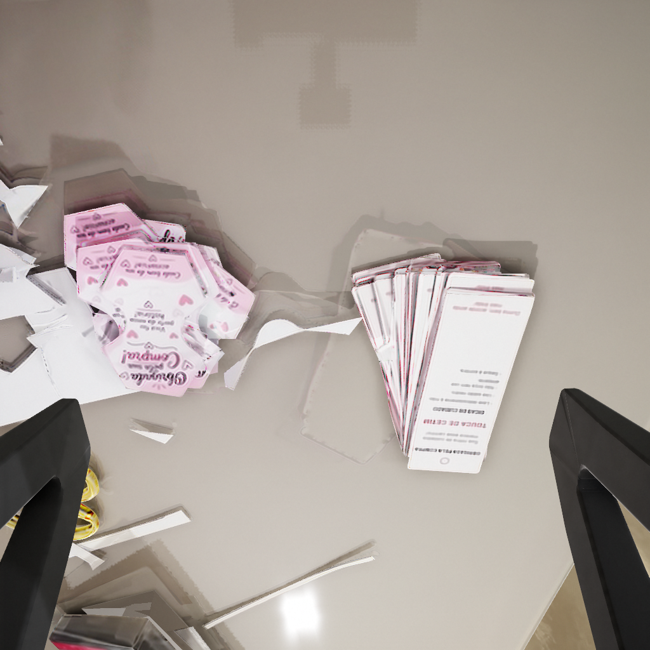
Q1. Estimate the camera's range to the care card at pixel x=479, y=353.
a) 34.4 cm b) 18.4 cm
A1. a

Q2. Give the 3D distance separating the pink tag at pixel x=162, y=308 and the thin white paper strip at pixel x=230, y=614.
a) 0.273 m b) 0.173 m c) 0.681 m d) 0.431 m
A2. a

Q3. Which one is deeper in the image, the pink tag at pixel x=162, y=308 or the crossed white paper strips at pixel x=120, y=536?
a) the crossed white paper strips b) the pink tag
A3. a

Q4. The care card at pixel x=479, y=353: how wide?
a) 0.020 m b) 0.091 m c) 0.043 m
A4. c

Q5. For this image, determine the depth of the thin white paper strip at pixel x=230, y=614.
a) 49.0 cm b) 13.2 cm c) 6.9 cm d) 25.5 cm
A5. a

